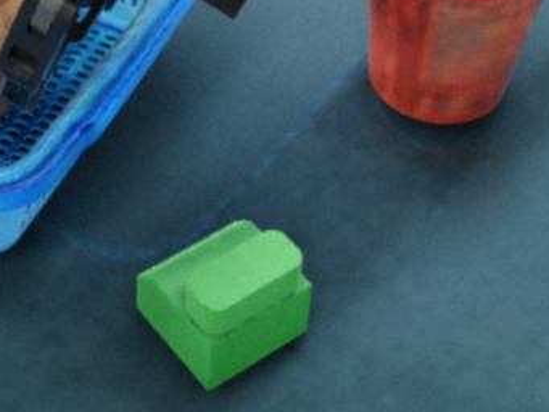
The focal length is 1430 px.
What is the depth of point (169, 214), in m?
0.78
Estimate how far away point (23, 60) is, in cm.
70.4
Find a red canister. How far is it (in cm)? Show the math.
Location: (472, 66)
Edge pixels: (368, 28), (518, 57)
Apparent size = sqrt((518 - 368)**2 + (57 - 28)**2) = 153 px
Physical size ~ 8.6 cm
Distance from the camera = focal length * physical size / apparent size = 1430 * 8.6 / 153 = 80.4 cm
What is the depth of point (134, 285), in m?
0.74
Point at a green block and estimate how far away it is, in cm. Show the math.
Location: (235, 282)
Edge pixels: (196, 243), (265, 355)
Apparent size = sqrt((265 - 196)**2 + (355 - 243)**2) = 132 px
Physical size ~ 6.5 cm
Distance from the camera = focal length * physical size / apparent size = 1430 * 6.5 / 132 = 70.4 cm
